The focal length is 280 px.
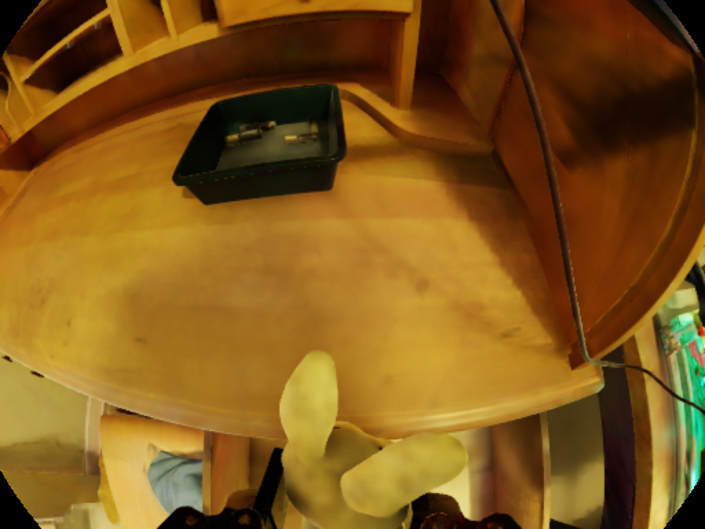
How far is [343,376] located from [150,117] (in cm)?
55.8

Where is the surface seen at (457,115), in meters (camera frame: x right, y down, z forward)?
(0.146, -0.207, 0.333)

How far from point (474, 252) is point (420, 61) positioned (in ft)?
1.301

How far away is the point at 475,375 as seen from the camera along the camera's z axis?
0.598 ft

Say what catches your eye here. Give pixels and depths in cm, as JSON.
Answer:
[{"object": "black open box", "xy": [230, 170], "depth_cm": 22.3}]

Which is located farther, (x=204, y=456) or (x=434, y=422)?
(x=204, y=456)

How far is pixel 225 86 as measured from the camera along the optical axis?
41.1cm

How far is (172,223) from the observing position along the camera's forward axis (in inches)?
10.26

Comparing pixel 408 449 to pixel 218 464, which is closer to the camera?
pixel 408 449

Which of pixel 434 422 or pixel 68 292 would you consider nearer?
pixel 434 422

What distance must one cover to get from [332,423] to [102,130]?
716 mm

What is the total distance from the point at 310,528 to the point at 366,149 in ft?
1.143

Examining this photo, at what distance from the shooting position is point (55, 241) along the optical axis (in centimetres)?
25.7

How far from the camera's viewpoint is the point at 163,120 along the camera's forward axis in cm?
40.0

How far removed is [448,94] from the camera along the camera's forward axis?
0.370 meters

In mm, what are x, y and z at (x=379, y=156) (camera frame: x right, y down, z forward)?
(31, -125, 307)

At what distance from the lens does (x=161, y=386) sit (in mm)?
175

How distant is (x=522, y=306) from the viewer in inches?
8.23
